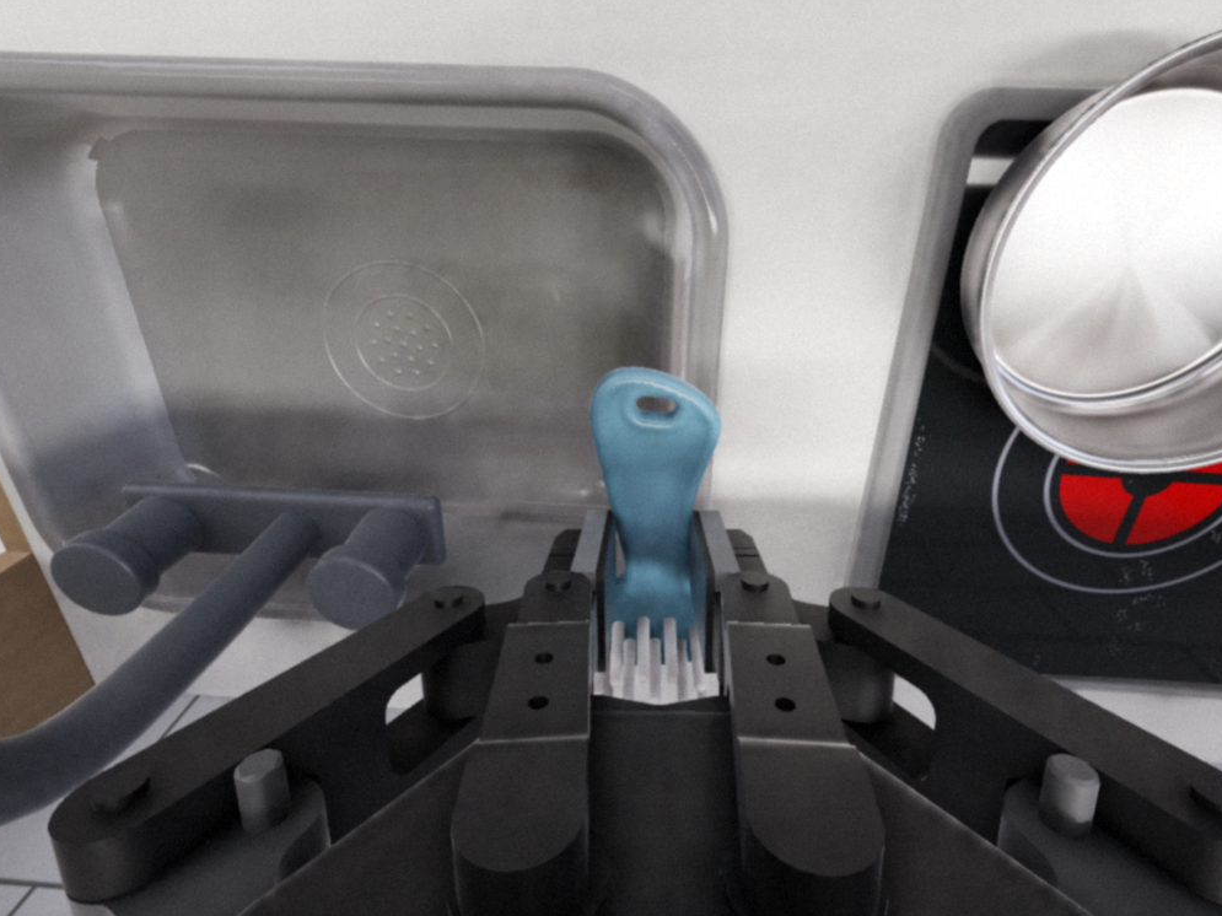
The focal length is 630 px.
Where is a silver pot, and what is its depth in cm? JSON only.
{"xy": [1092, 270], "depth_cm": 16.7}
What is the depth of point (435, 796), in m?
0.069
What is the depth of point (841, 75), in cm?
15.7
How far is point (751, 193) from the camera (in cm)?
17.0
